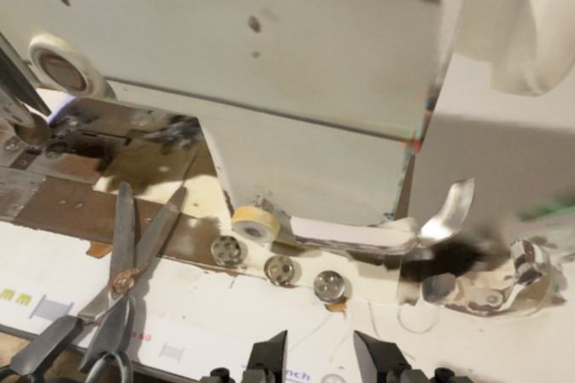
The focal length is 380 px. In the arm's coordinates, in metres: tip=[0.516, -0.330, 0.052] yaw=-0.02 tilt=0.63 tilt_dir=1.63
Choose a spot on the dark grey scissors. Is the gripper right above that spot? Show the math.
Dark grey scissors: at (127, 268)
Spot straight below the gripper: (322, 371)
Error right in the image ≈ -0.159 m
Error up in the image ≈ 0.079 m
Image right, in the arm's axes = (cos(yaw), sin(yaw)) = (cos(-0.02), sin(-0.02)) = (1.000, -0.020)
Image up, in the arm's axes = (-sin(yaw), cos(yaw)) = (0.020, 1.000)
Move = error right * image right + error up * image up = -0.159 * (1.000, -0.020) + 0.079 * (0.020, 1.000) = (-0.157, 0.082) m
Target = tip + move = (0.516, -0.330) + (-0.157, 0.082) = (0.359, -0.248) m
Distance to move = sqrt((-0.157)^2 + 0.082^2) = 0.177 m
Lined up (within 0.02 m)? 0.177 >= 0.02, so no
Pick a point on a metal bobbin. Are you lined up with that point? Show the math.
Metal bobbin: at (328, 282)
Spot straight below the gripper: (322, 371)
Error right in the image ≈ 0.007 m
Error up in the image ≈ 0.062 m
Image right, in the arm's axes = (cos(yaw), sin(yaw)) = (cos(-0.02), sin(-0.02)) = (1.000, -0.020)
Image up, in the arm's axes = (-sin(yaw), cos(yaw)) = (0.020, 1.000)
Move = error right * image right + error up * image up = 0.007 * (1.000, -0.020) + 0.062 * (0.020, 1.000) = (0.008, 0.062) m
Target = tip + move = (0.516, -0.330) + (0.008, 0.062) = (0.524, -0.268) m
Distance to move = sqrt(0.008^2 + 0.062^2) = 0.063 m
Lined up (within 0.02 m)? 0.063 >= 0.02, so no
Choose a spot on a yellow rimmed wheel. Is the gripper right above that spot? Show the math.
Yellow rimmed wheel: at (241, 222)
Spot straight below the gripper: (322, 371)
Error right in the image ≈ -0.056 m
Error up in the image ≈ 0.092 m
Image right, in the arm's axes = (cos(yaw), sin(yaw)) = (cos(-0.02), sin(-0.02)) = (1.000, -0.020)
Image up, in the arm's axes = (-sin(yaw), cos(yaw)) = (0.020, 1.000)
Move = error right * image right + error up * image up = -0.056 * (1.000, -0.020) + 0.092 * (0.020, 1.000) = (-0.054, 0.093) m
Target = tip + move = (0.516, -0.330) + (-0.054, 0.093) = (0.462, -0.237) m
Distance to move = sqrt((-0.054)^2 + 0.093^2) = 0.108 m
Lined up (within 0.02 m)? 0.108 >= 0.02, so no
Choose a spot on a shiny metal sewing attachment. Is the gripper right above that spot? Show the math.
Shiny metal sewing attachment: at (530, 286)
Spot straight below the gripper: (322, 371)
Error right in the image ≈ 0.161 m
Error up in the image ≈ 0.057 m
Image right, in the arm's axes = (cos(yaw), sin(yaw)) = (cos(-0.02), sin(-0.02)) = (1.000, -0.020)
Image up, in the arm's axes = (-sin(yaw), cos(yaw)) = (0.020, 1.000)
Move = error right * image right + error up * image up = 0.161 * (1.000, -0.020) + 0.057 * (0.020, 1.000) = (0.162, 0.054) m
Target = tip + move = (0.516, -0.330) + (0.162, 0.054) = (0.678, -0.276) m
Distance to move = sqrt(0.162^2 + 0.054^2) = 0.171 m
Lined up (within 0.02 m)? 0.171 >= 0.02, so no
